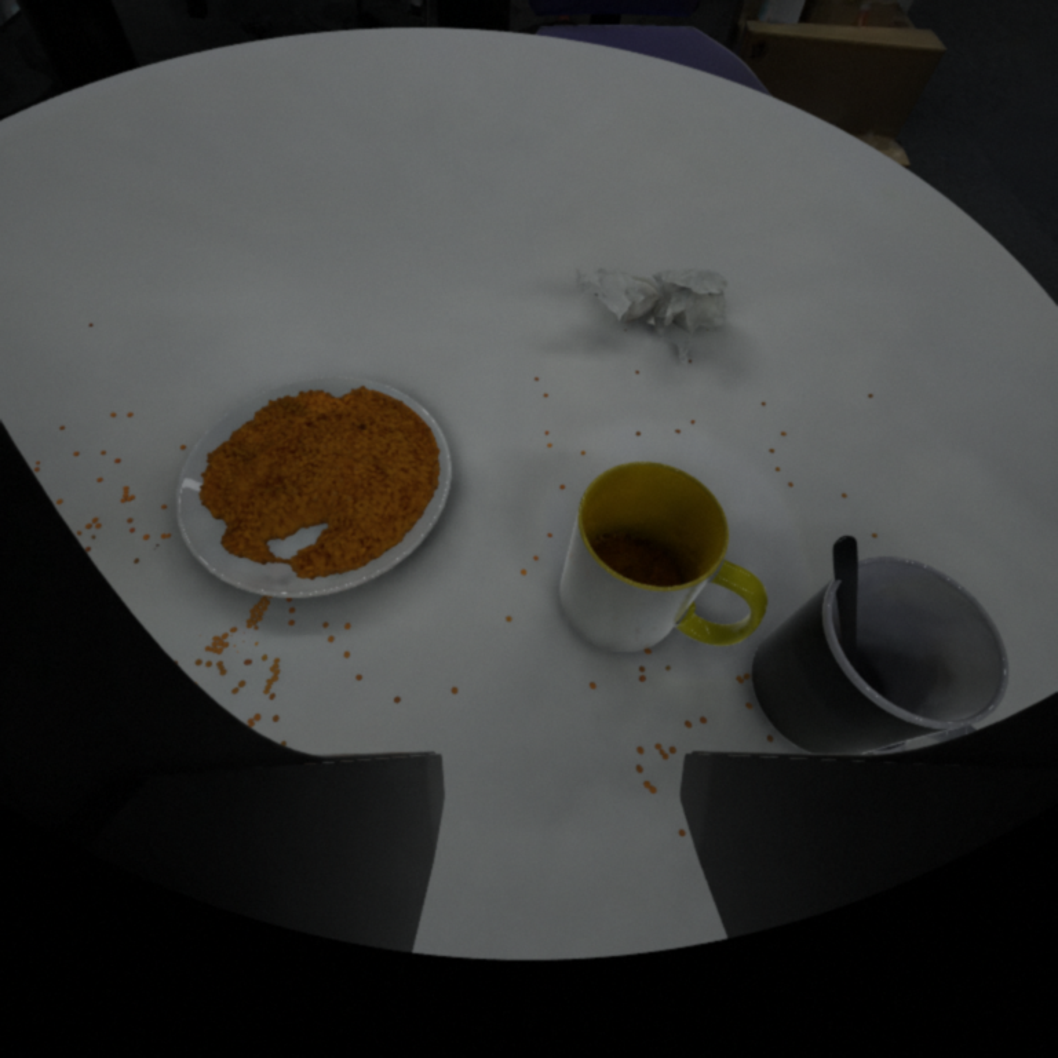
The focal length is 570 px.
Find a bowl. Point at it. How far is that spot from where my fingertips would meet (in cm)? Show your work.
Where the fingertips would meet: pixel (562, 773), depth ≈ 11.5 cm
Bowl: pixel (208, 528), depth ≈ 38.7 cm
Forward = object depth − fingertip depth = 38.7 − 11.5 = 27.2 cm
Right of the fingertips ≈ -22.3 cm
Down from the fingertips ≈ -4.9 cm
Distance = √(forward² + right² + down²) = √(27.2² + (-22.3)² + (-4.9)²) = 35.5 cm
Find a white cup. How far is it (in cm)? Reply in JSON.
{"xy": [633, 587], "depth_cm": 29.3}
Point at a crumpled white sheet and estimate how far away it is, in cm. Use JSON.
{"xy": [690, 302], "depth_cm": 51.5}
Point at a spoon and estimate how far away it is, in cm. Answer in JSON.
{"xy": [849, 610], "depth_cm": 30.5}
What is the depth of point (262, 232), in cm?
56.8
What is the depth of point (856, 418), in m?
0.490
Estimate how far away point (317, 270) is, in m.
0.544
